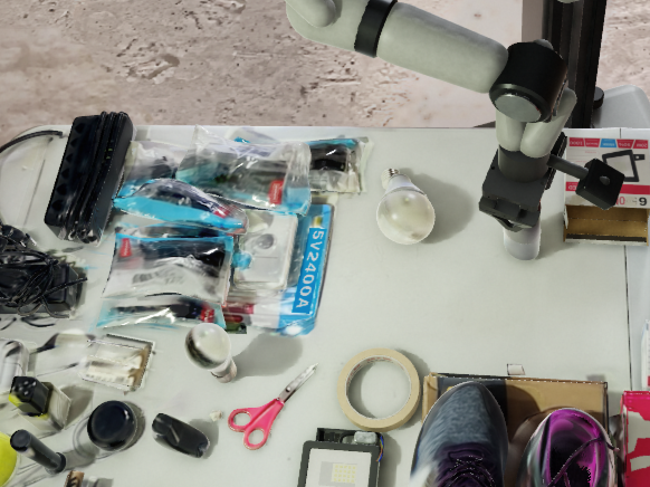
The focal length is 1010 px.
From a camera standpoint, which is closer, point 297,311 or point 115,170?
point 297,311

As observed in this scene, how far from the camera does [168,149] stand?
1415 mm

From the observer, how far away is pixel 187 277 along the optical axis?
125.9 centimetres

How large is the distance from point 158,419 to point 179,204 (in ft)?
0.912

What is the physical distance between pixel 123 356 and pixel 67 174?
0.268m

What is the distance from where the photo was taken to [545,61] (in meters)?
0.944

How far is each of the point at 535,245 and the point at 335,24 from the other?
0.421 meters

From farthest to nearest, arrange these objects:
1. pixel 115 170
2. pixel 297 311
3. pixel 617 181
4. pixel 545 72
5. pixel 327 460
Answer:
pixel 115 170 > pixel 297 311 > pixel 327 460 > pixel 617 181 > pixel 545 72

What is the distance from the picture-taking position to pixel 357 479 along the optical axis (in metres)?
1.160

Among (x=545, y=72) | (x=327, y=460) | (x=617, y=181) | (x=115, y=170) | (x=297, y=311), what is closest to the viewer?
(x=545, y=72)

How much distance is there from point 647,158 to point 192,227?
59.2 cm

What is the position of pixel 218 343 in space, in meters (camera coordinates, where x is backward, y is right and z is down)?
(-1.169, -0.121, 0.113)

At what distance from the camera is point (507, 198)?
108.8cm

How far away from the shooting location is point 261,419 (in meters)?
1.228

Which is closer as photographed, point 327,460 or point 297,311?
point 327,460

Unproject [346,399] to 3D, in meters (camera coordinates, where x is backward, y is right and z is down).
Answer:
(-1.206, 0.026, 0.184)

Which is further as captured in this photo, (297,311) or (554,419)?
(297,311)

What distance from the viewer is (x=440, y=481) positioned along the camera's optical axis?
969mm

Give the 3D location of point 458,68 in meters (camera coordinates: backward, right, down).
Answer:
(-0.959, 0.128, -0.168)

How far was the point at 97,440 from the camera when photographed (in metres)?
1.229

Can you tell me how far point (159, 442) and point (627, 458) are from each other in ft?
1.731

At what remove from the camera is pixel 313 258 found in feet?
4.317

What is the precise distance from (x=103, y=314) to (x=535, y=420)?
1.885 feet
